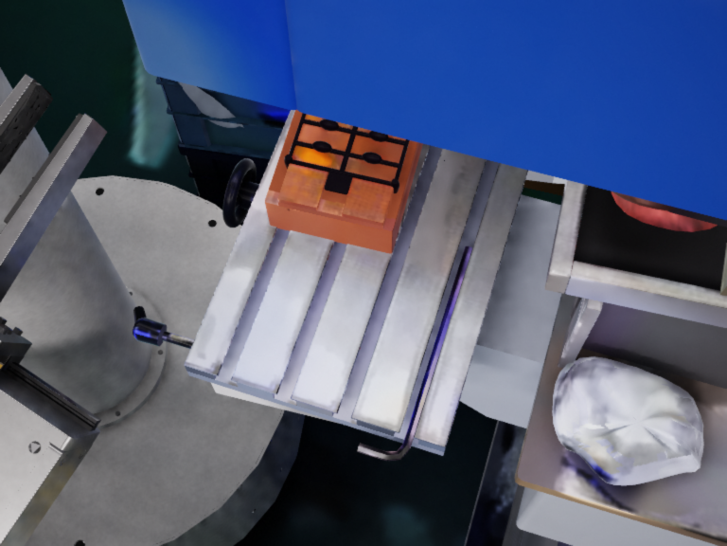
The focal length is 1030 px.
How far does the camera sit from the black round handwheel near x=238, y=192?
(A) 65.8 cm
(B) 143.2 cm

A

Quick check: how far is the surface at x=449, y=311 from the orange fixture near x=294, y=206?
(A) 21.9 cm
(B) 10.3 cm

B

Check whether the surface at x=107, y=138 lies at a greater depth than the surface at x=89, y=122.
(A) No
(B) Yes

B

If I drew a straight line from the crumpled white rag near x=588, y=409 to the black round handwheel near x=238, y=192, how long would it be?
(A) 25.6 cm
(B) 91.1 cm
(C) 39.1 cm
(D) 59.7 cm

A

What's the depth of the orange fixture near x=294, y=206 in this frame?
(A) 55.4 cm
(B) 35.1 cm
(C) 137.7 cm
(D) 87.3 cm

A

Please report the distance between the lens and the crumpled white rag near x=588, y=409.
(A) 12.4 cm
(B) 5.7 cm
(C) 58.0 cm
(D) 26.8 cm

C

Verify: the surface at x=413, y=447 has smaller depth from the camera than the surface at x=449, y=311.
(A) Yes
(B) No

B

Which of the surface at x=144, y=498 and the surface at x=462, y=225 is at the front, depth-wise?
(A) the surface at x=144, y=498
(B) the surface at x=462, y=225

B

